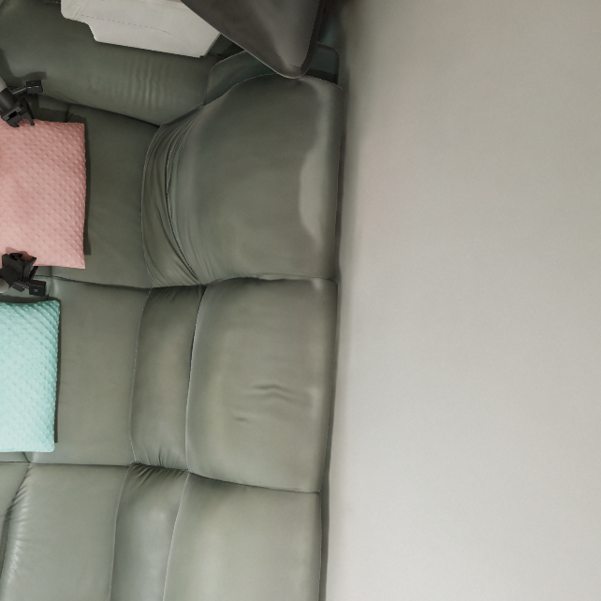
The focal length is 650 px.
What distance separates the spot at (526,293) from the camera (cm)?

106

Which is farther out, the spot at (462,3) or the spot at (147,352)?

spot at (147,352)

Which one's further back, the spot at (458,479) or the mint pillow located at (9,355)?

mint pillow located at (9,355)

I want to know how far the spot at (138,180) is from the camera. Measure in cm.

212

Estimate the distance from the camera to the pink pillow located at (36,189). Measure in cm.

187

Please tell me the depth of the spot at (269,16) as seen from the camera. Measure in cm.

166

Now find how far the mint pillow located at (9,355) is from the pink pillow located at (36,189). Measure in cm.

47

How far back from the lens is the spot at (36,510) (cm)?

190

